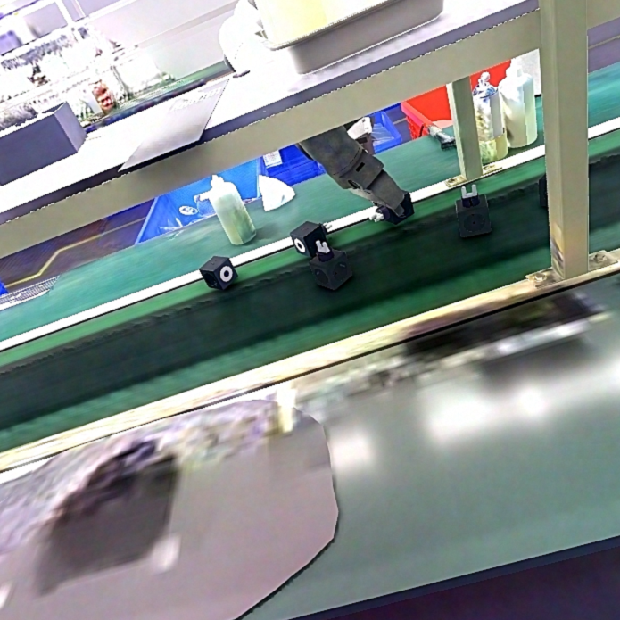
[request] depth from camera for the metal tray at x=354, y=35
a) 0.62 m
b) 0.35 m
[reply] a
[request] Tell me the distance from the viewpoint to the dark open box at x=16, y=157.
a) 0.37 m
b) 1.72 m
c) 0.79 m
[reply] c
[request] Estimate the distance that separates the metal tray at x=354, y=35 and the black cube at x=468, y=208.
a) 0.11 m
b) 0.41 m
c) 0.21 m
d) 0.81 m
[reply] b
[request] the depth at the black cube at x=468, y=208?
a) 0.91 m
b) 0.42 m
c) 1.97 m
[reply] a
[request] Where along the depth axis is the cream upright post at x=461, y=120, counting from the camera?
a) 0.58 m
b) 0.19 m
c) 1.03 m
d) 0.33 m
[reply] c
